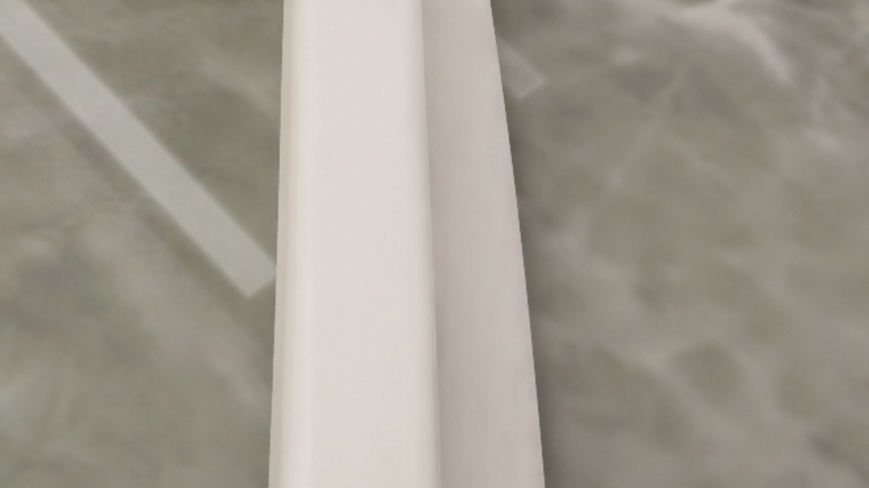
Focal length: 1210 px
From the jaws, how far left or right is pixel x=383, y=168 (millimetres)? Format: JSON Use signs: + is left.
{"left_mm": 5}
which closer to fingertip, pixel x=536, y=307 or pixel x=851, y=383
Format: JSON
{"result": "pixel x=536, y=307"}
Please estimate how far pixel x=383, y=168 lies ahead of the gripper tips along its pointing axis. [millimetres] Format: JSON
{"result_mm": 13}
